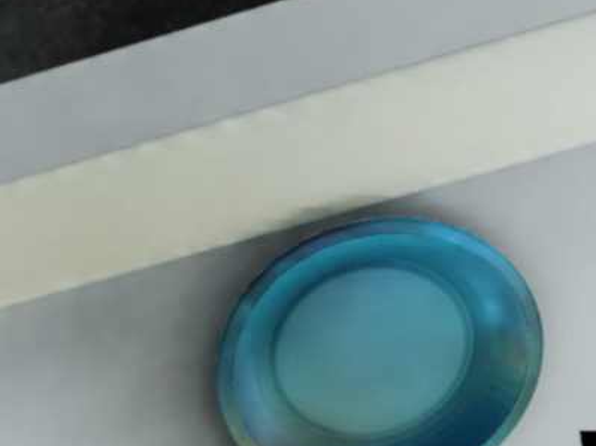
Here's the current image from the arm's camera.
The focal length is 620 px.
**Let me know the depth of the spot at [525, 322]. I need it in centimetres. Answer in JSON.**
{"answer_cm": 19}

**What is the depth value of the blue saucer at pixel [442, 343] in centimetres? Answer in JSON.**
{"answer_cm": 20}

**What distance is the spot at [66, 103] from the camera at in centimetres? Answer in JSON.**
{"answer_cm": 18}

